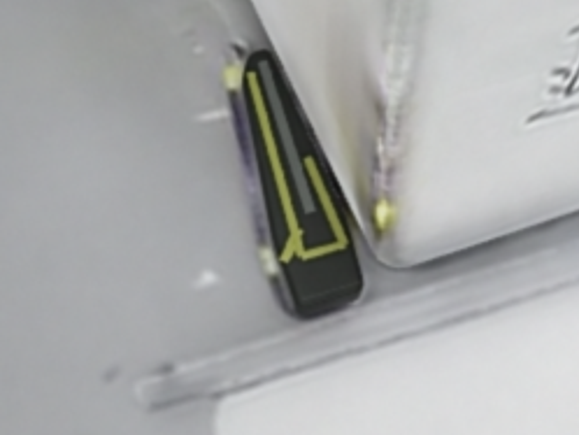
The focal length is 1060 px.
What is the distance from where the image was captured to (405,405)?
0.490m

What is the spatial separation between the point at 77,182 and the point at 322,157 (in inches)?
5.05

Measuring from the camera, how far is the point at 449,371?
0.498 m

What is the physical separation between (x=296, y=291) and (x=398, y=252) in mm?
51

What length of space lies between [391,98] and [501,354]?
0.149 meters

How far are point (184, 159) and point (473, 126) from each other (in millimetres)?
179

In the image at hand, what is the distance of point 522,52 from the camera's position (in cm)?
39.4

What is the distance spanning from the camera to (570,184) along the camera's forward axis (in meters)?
0.506

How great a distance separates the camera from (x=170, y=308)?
513 mm

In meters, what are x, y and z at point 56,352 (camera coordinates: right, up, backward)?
(-0.111, -0.064, -0.502)

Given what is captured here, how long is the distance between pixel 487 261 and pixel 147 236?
0.165 m

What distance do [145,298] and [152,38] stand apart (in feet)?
0.532

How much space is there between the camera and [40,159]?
0.556 m

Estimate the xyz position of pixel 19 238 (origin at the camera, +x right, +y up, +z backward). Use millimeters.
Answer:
(-138, -11, -532)

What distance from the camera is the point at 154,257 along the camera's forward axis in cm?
52.7

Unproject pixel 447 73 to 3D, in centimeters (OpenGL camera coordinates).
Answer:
(5.7, 5.2, -38.8)

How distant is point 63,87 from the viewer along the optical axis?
1.899 ft

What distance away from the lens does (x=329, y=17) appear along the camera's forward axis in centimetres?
45.9
